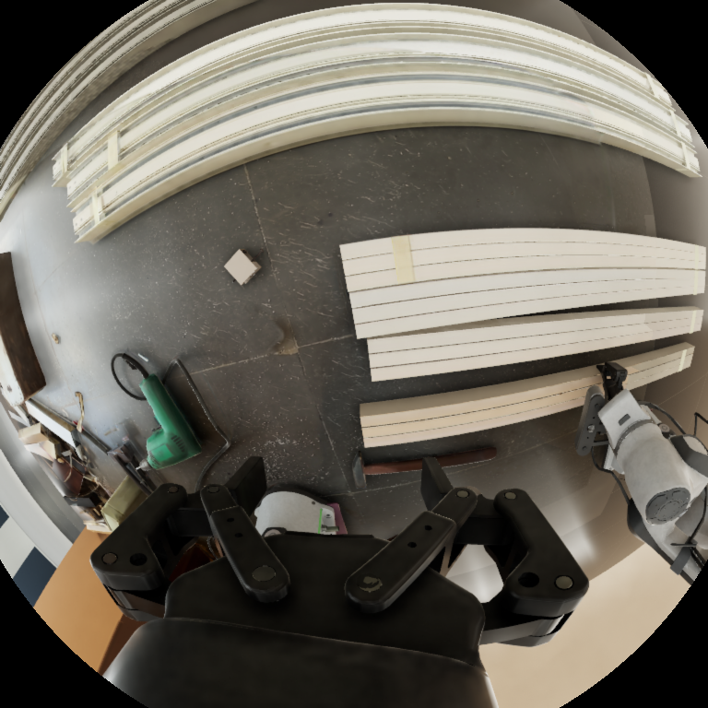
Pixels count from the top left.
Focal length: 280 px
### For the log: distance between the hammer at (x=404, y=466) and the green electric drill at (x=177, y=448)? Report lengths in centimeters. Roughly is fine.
44 centimeters.

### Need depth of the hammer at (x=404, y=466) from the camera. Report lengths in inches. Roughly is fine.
20 inches.

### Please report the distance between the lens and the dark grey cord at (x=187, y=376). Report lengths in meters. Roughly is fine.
0.39 meters.

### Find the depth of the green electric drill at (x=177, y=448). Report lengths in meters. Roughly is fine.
0.46 meters.

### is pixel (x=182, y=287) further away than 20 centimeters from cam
Yes.

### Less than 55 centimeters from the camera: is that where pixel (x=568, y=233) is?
Yes.

